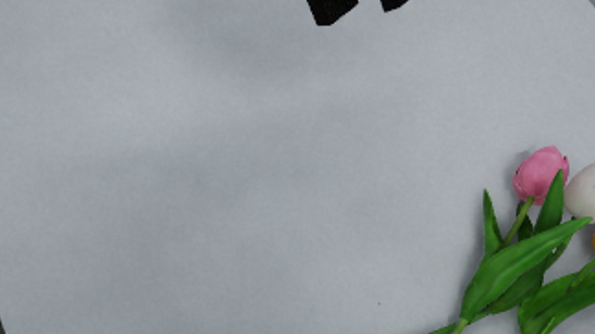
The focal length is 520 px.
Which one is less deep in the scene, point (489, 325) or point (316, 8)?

point (316, 8)

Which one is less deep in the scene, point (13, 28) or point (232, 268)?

point (232, 268)

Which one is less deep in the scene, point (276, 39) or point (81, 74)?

point (81, 74)

